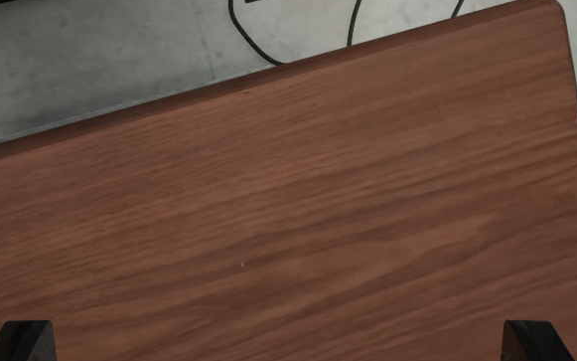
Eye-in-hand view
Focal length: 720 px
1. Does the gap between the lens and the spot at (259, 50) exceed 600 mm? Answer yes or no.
yes
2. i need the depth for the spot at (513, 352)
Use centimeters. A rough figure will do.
about 12 cm
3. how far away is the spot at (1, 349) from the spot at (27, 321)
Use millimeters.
about 8 mm
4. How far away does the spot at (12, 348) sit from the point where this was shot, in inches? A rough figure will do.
about 4 in
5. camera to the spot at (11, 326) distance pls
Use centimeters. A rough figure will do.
about 12 cm
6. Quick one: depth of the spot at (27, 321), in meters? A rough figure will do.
about 0.12 m
